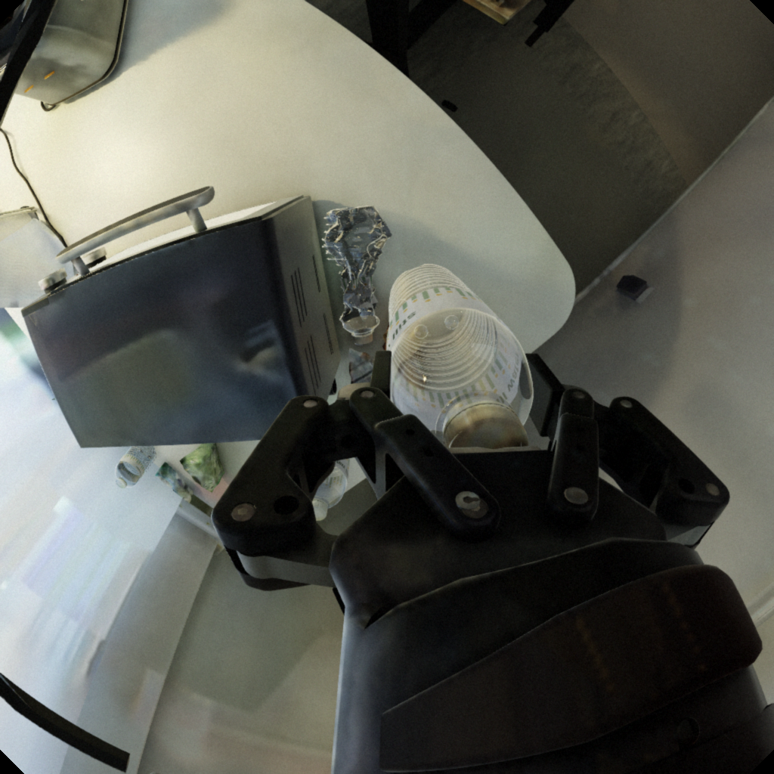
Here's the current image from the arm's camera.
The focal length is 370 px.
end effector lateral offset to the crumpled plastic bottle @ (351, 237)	7.9 cm left.
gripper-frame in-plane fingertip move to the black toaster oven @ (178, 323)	22.4 cm left, 1.8 cm down.
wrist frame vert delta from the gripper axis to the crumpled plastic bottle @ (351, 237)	3.3 cm up.
